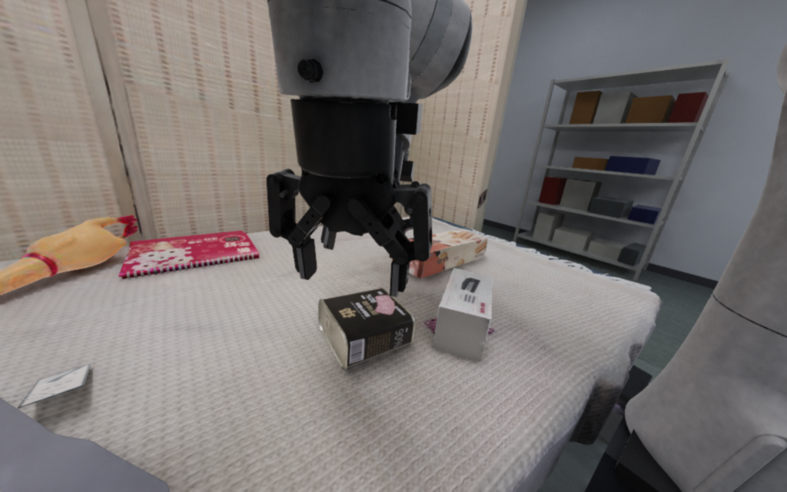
Question: Ignore everything else; how wide is the black can?
Answer: approximately 10.9 cm

Question: Where along the depth axis is the red calendar, counting from the camera?
Answer: approximately 53.6 cm

Question: Before I do anything, I need to know how wide the white box at (469,299) is.
Answer: approximately 6.1 cm

Question: What is the distance between the yellow rubber chicken at (83,250) and the black can at (366,317), measured point to point?
Answer: approximately 49.4 cm

